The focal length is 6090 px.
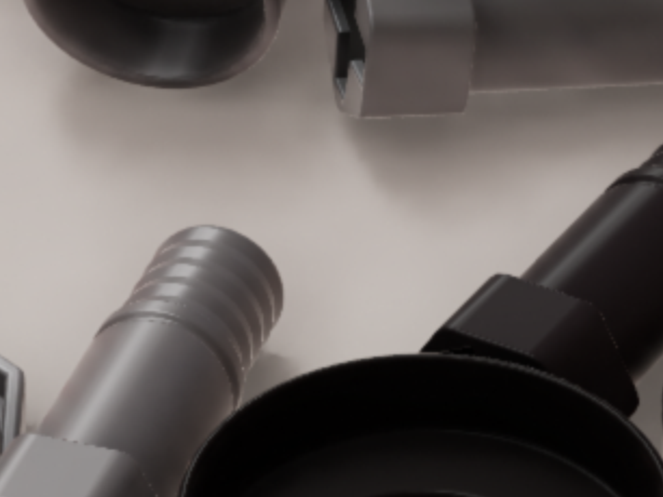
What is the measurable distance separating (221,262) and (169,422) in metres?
0.026

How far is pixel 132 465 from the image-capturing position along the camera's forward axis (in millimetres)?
550

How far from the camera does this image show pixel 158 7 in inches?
24.82

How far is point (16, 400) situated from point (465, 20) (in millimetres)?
64

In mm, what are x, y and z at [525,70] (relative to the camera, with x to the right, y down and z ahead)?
(20, -18, 614)

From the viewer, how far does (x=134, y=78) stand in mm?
626

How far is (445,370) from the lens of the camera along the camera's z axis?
553 mm

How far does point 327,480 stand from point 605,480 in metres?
0.025

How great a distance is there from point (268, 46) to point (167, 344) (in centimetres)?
5.9

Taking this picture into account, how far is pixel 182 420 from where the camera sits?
1.846 feet

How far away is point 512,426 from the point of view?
55.5 centimetres

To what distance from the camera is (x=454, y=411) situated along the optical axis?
0.556 metres

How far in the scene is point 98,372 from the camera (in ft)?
1.852

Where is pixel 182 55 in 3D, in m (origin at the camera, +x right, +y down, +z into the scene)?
(-0.015, -0.020, 0.627)
